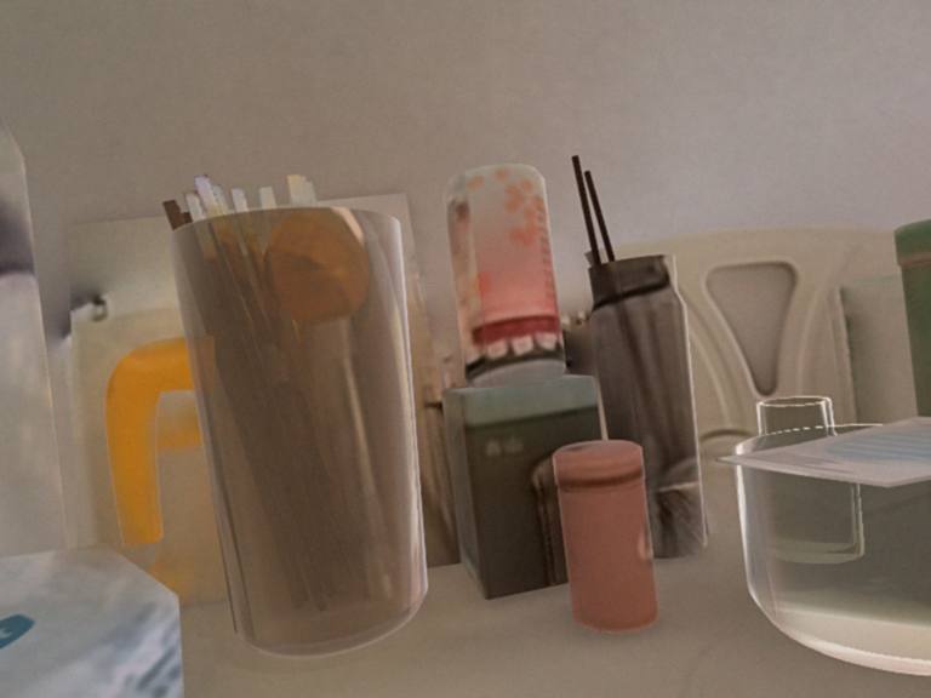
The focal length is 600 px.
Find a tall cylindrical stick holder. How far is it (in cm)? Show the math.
Location: (661, 360)
Opposite edges: (630, 258), (668, 558)
Span in the image = √((668 - 630)² + (558 - 258)²) = 302 px
True span ≈ 18.2 cm
Depth = focal length · true span / span in the image = 600 · 18.2 / 302 = 36.2 cm
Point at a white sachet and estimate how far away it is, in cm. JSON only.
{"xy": [908, 459], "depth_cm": 23.5}
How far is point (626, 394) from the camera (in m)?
0.37
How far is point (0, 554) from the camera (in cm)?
32.7
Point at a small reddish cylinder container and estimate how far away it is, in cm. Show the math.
Location: (607, 575)
Opposite edges: (601, 492), (618, 633)
Span in the image = √((618 - 601)² + (633 - 492)²) = 142 px
True span ≈ 6.6 cm
Depth = focal length · true span / span in the image = 600 · 6.6 / 142 = 27.9 cm
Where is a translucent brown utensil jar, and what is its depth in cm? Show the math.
Location: (332, 560)
Opposite edges: (244, 212), (278, 659)
Span in the image = √((278 - 244)² + (659 - 212)²) = 448 px
True span ≈ 21.2 cm
Depth = focal length · true span / span in the image = 600 · 21.2 / 448 = 28.4 cm
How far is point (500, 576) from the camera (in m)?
0.33
